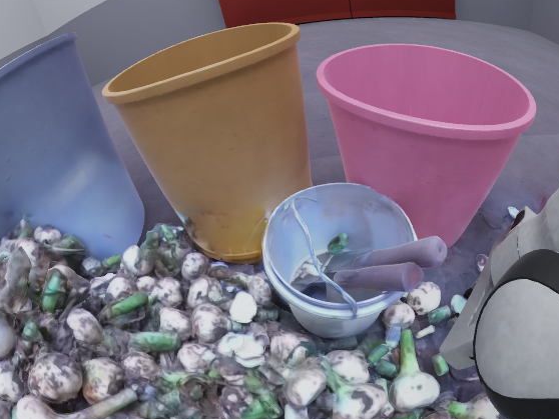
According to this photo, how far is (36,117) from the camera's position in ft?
0.911

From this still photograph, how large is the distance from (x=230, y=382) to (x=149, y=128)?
31.5 centimetres

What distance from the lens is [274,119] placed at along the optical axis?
0.323m

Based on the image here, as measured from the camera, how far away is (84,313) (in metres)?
0.256

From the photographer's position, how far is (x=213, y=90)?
0.263m

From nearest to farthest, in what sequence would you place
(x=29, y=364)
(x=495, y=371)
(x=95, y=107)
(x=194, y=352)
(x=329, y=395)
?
(x=495, y=371)
(x=29, y=364)
(x=329, y=395)
(x=194, y=352)
(x=95, y=107)

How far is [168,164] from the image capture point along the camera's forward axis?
328 mm

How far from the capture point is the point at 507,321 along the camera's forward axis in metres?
0.107

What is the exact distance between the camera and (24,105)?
253 mm

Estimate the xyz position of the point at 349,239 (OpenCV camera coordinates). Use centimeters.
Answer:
(10.3, 4.4, 41.4)

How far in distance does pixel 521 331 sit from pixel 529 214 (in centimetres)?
22.7

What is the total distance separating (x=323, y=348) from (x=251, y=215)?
201 millimetres

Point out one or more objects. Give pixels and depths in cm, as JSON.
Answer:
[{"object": "purple cylinder", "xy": [383, 281], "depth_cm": 24.0}, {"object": "orange pail", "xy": [246, 124], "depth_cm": 30.3}, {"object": "pink pail", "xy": [442, 139], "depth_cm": 23.5}, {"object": "garlic bulb", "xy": [89, 333], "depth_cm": 24.2}]

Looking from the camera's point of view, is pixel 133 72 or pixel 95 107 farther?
pixel 95 107

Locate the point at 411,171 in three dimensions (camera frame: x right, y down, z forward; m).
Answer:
(0.142, -0.041, 0.285)

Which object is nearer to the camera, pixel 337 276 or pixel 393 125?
pixel 393 125

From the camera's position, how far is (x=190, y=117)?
0.277 metres

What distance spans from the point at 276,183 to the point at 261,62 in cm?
16.3
